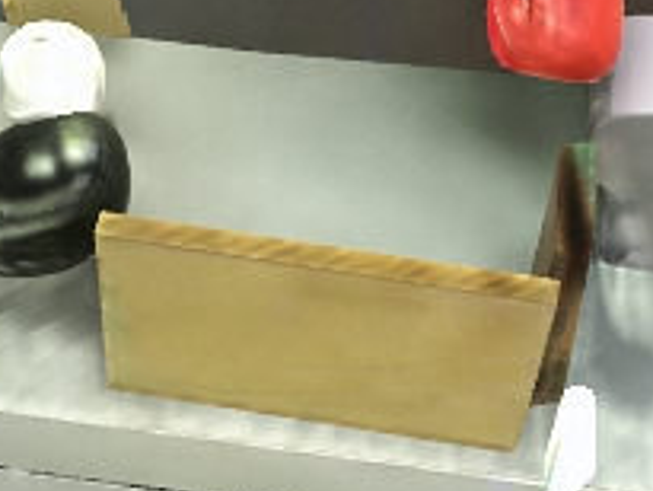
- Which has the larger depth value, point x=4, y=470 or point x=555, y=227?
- Point x=4, y=470.
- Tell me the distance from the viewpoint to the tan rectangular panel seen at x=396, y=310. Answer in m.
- ~0.749 metres.
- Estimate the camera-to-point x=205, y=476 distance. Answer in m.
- ~0.853 metres.
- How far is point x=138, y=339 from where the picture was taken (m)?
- ~0.794 metres.
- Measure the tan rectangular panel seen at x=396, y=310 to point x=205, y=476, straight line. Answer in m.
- ~0.160 metres.
